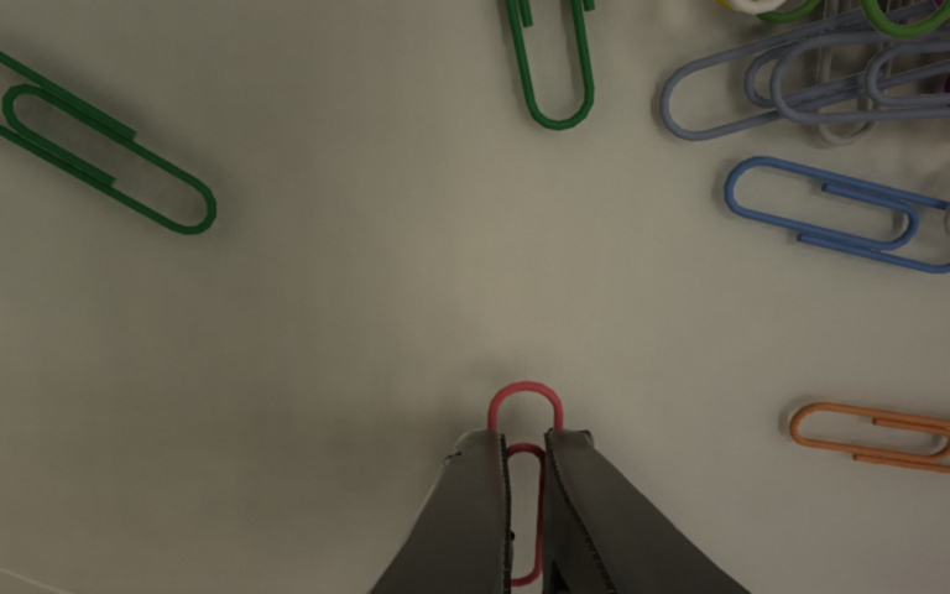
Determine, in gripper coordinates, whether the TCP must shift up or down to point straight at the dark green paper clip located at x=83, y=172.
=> Up
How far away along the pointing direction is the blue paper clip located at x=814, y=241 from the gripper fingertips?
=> 0.009m
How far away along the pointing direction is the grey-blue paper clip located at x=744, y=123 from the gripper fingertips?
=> 0.009m
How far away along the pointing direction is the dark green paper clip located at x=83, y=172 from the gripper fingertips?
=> 0.009m
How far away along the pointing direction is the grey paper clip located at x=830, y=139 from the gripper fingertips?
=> 0.009m
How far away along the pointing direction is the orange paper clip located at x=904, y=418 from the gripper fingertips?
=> 0.010m
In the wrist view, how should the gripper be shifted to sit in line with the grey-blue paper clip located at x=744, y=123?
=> Right: 0.022m; up: 0.039m
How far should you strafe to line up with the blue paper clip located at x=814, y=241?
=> Right: 0.032m
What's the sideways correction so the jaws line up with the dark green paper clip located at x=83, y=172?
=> Left: 0.047m
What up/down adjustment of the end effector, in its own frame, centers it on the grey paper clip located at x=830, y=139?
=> Up: 0.037m
